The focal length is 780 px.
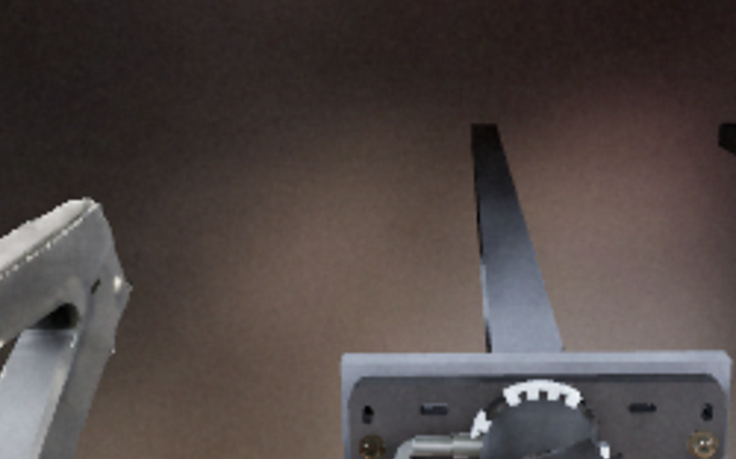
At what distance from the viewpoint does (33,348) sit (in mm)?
107

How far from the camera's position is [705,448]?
0.408m

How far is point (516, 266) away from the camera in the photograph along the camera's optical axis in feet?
2.076

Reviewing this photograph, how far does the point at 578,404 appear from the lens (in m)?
0.403

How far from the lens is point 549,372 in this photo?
1.379ft

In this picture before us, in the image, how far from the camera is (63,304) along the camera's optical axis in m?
0.104

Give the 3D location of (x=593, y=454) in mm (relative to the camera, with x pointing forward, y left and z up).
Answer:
(302, -88, -87)

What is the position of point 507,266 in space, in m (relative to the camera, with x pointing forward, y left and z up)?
(0.634, -0.116, -0.030)

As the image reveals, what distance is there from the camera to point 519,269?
0.626 meters

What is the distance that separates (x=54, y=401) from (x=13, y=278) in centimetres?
1.9

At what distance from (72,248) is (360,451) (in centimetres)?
34.9

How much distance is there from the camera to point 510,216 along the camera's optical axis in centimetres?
78.2

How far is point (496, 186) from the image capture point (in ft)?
2.991

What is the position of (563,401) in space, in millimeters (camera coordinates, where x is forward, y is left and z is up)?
(404, -103, -88)
